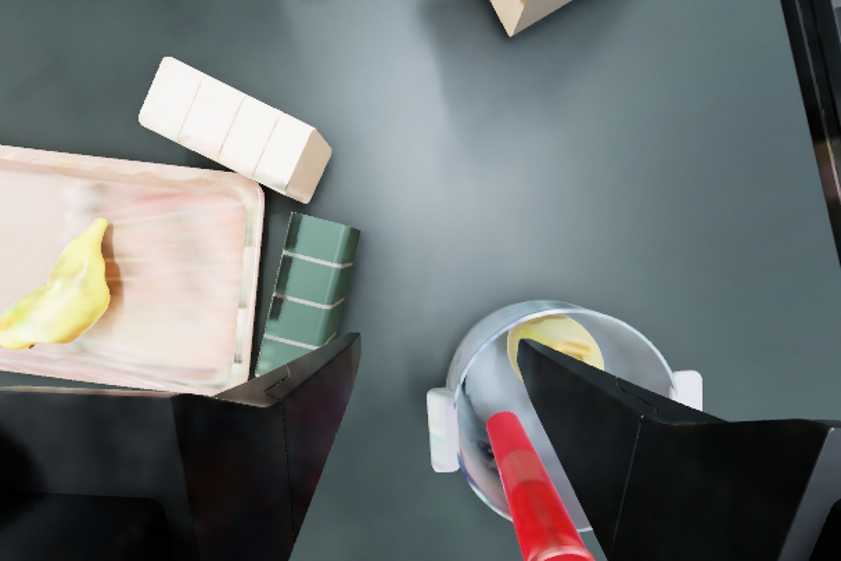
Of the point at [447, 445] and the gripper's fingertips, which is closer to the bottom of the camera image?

the point at [447, 445]

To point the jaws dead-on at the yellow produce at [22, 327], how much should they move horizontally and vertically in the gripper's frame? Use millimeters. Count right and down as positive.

(-231, 12)

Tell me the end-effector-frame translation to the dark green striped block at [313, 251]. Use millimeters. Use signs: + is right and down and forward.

(-67, -30, 50)

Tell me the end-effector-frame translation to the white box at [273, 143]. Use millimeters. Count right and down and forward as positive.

(-88, -88, 59)

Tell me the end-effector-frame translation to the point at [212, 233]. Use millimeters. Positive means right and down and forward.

(-150, -36, 85)

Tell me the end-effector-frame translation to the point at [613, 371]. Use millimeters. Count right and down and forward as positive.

(119, 51, 66)

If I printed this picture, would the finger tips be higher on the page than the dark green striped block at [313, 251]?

no

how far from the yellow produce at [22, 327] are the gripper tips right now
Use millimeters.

234

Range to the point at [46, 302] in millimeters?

158

